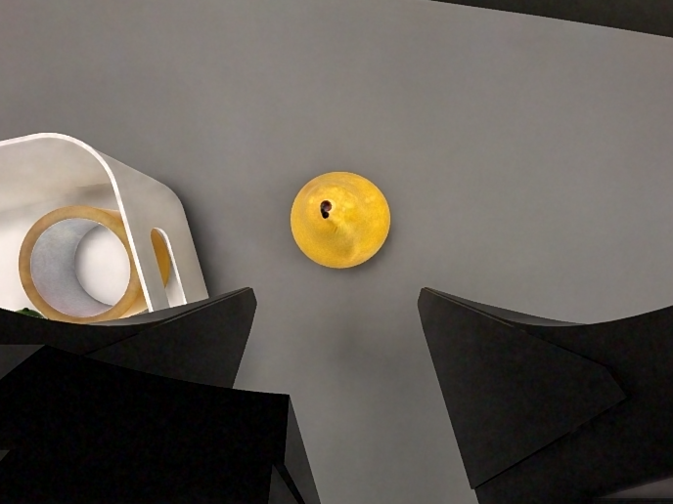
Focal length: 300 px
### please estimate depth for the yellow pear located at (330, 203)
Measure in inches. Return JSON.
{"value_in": 7.0}

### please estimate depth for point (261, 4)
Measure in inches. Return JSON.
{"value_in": 10.4}

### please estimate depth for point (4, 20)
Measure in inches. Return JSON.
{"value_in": 10.4}

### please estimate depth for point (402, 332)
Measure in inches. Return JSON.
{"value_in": 10.8}

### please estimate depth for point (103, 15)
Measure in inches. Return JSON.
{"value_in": 10.4}

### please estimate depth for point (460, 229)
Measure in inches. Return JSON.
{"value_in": 10.7}

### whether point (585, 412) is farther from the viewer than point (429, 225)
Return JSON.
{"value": false}

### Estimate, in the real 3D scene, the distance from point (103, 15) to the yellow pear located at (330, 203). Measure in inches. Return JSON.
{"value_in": 10.9}

